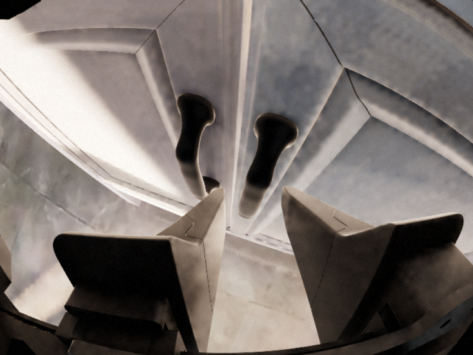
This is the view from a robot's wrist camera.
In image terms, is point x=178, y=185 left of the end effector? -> yes
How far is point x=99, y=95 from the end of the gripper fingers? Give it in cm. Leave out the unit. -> 12.6
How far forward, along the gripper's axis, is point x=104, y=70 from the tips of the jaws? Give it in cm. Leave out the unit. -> 2.9
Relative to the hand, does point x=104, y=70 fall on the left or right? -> left
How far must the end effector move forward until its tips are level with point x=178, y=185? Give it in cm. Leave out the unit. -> 16.9
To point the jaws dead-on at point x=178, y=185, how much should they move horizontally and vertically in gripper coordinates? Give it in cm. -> 7.5 left and 7.7 down
